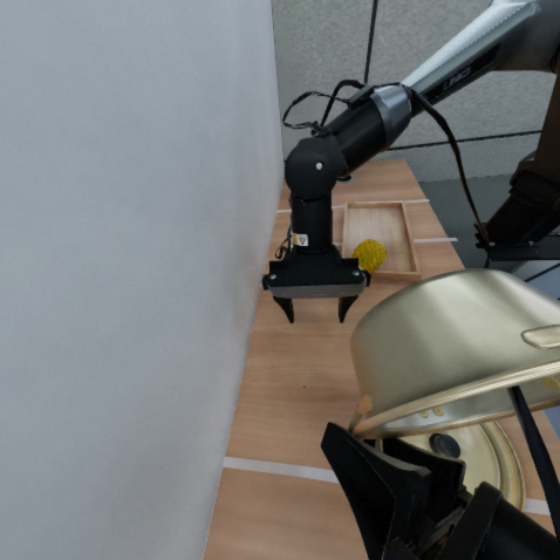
The distance between the camera and the point at (107, 150) comes out to 12 cm.
Seen from the camera, the gold pot at (493, 341) lies at a depth of 8 cm.
The point at (229, 35) sits 26 cm from the camera.
The distance between the lens and the point at (102, 337) is 12 cm.
Seen from the camera, the point at (38, 315) lies at a depth of 9 cm.
From the look of it, the point at (182, 543) is 20 cm from the camera.
